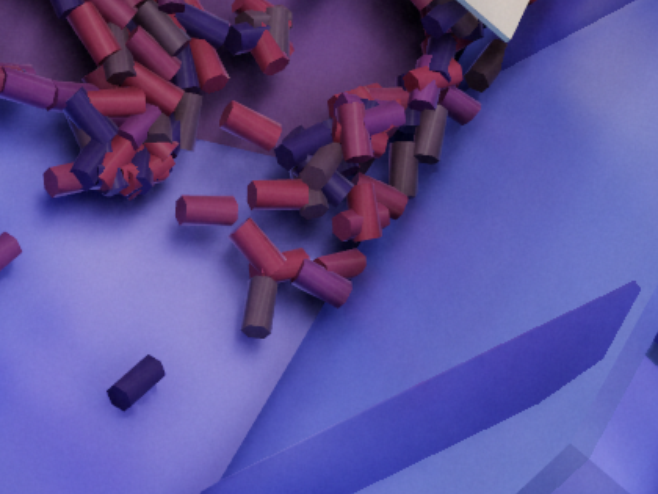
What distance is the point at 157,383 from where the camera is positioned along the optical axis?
1.318 feet

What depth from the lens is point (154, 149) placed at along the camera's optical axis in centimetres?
40.3

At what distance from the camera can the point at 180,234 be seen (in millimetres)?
412

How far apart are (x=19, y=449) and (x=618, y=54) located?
0.09 meters

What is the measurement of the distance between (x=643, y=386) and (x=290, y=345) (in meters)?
0.10

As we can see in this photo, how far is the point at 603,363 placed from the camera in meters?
0.33

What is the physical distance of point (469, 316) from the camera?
373mm

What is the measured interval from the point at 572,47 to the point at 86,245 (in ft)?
0.22

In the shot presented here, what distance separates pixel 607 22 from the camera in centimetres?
41.3

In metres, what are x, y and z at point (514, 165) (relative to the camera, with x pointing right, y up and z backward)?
(0.023, 0.010, -0.400)

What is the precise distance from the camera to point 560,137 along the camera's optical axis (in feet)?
1.29

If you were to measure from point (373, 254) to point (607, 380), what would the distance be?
98 millimetres

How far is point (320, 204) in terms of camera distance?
1.353 ft

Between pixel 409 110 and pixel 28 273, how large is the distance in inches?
2.25

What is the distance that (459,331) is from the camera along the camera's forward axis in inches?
14.62

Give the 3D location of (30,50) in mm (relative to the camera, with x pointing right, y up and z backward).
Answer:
(-37, 24, -408)

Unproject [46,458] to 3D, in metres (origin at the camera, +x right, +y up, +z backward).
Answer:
(-0.033, -0.025, -0.389)
